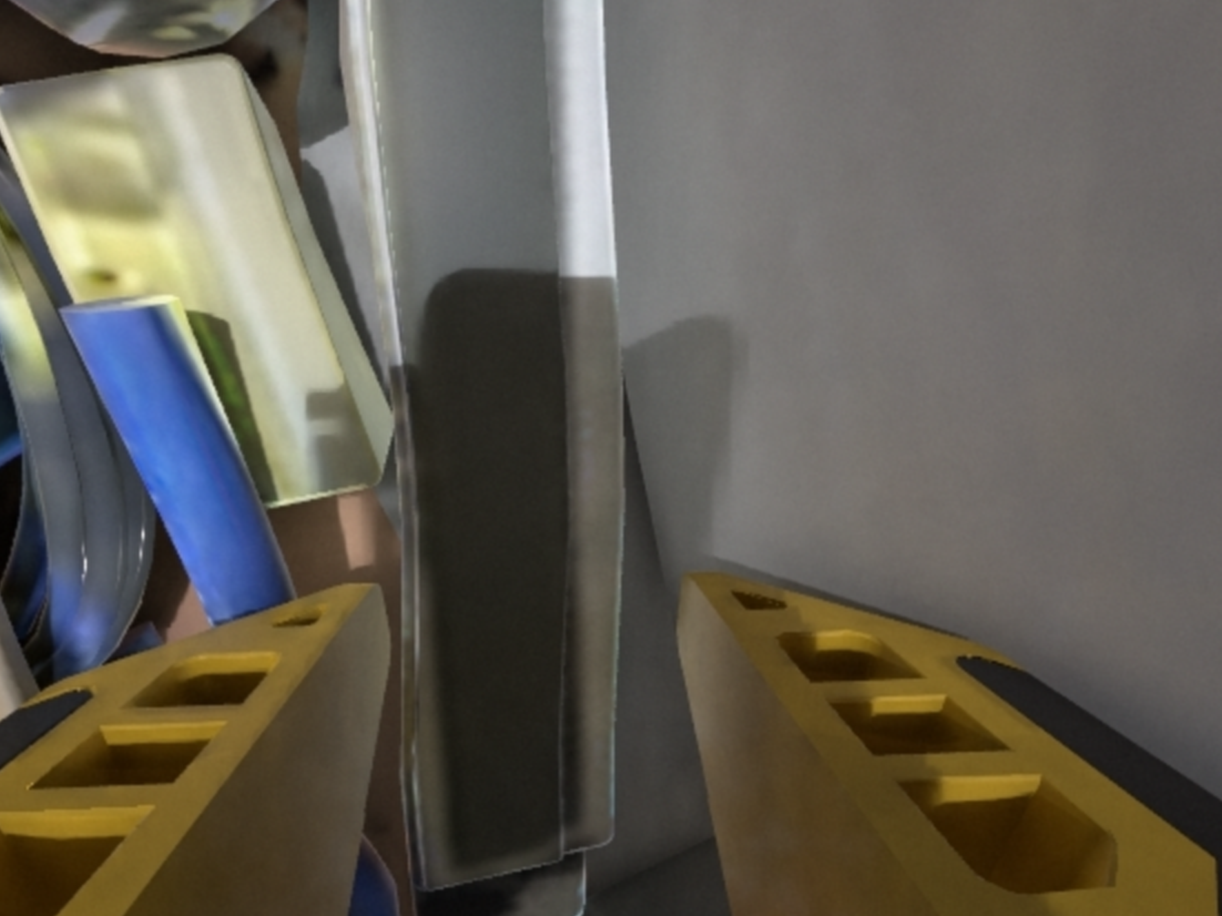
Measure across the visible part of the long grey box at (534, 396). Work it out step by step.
Physical size ~ 2.9 cm
Edge pixels: (392, 404), (623, 392)
Size in the image = sqrt((623 - 392)**2 + (404 - 392)**2) = 231 px
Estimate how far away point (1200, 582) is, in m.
0.050
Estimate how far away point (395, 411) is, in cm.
8.1
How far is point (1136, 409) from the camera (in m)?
0.050
